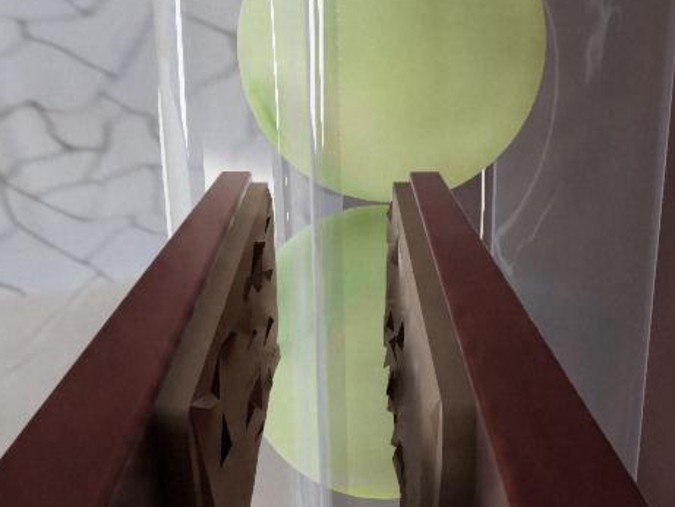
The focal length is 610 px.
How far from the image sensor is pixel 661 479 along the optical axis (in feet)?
0.379

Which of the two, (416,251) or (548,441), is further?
(416,251)

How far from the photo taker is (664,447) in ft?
0.373

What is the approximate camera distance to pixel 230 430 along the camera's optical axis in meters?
0.043

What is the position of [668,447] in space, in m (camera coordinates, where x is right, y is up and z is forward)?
(0.062, -0.036, 0.113)

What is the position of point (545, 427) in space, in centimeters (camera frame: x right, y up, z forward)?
(1.1, -0.9, 3.2)

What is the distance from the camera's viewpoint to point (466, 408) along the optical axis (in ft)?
0.113

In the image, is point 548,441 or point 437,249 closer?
point 548,441

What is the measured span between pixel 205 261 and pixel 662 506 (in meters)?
0.110

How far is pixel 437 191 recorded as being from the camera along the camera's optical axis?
2.48 inches

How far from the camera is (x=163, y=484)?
0.036 meters

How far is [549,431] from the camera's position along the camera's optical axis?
0.031m

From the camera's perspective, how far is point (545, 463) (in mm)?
29

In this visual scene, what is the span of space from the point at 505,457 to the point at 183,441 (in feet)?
0.057

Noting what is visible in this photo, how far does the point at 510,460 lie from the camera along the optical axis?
3.0 cm

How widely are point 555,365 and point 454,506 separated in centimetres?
1.0

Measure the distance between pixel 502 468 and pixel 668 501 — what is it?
107 millimetres

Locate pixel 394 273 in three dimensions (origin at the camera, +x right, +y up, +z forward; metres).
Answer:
(0.006, -0.002, 0.063)

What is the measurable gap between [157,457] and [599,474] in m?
0.023
